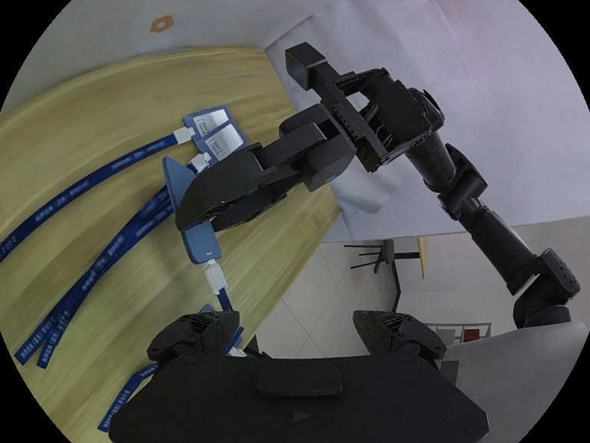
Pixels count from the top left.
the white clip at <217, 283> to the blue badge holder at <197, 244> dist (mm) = 41
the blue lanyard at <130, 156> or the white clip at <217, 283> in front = white clip
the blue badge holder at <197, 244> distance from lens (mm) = 185
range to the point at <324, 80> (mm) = 194
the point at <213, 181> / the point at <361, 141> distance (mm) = 141
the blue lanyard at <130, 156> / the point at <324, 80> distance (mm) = 291
